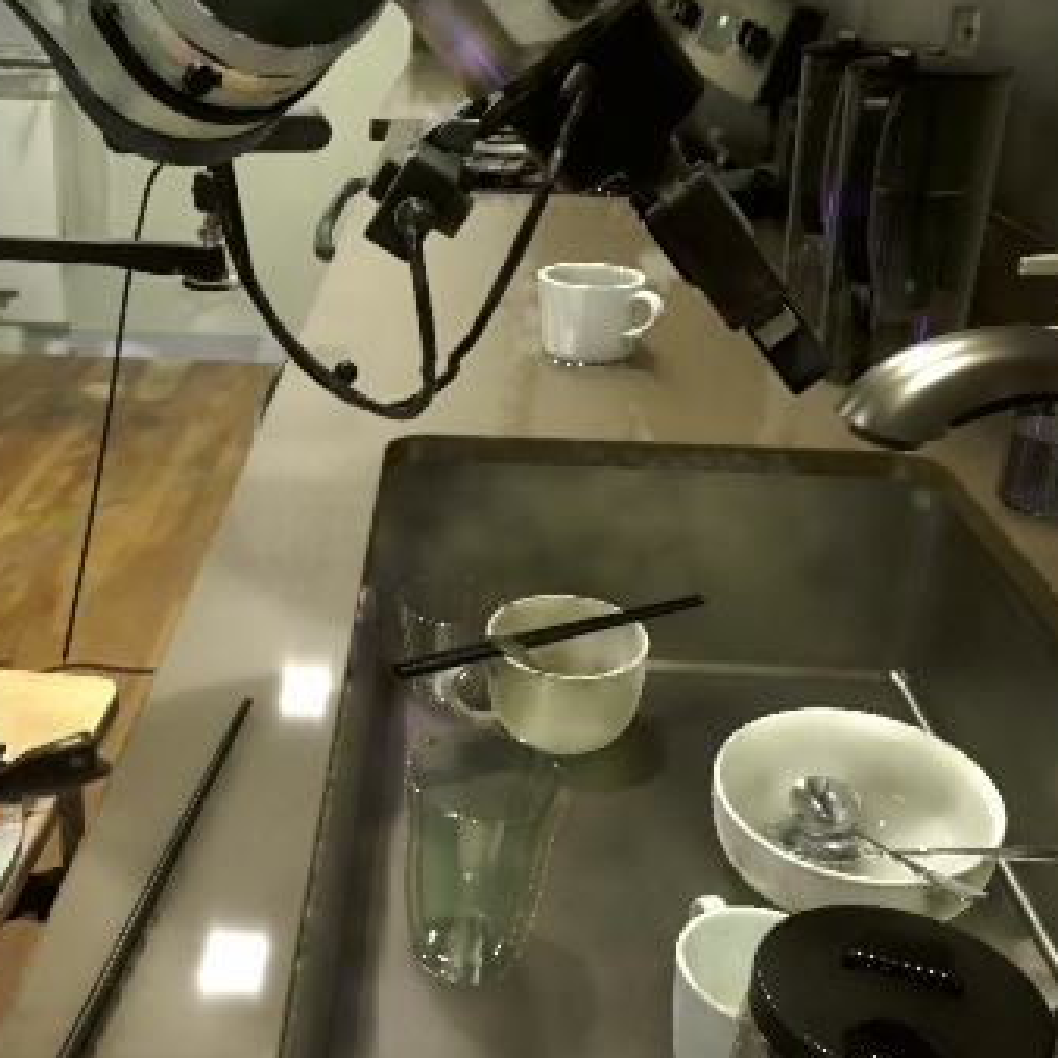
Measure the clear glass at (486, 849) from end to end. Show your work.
Physical span ≈ 13.3 cm
Edges: (486, 729), (486, 982)
Span in pixels = 982 − 729 = 253 px
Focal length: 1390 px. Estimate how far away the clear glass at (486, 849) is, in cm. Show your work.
Depth = focal length × physical span / span in pixels = 1390 × 13.3 / 253 = 73.1 cm
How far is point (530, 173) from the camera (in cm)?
201.5
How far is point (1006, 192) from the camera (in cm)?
128.5
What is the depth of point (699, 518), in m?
1.03
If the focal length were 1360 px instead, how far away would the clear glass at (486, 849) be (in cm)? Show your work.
Depth = focal length × physical span / span in pixels = 1360 × 13.3 / 253 = 71.5 cm
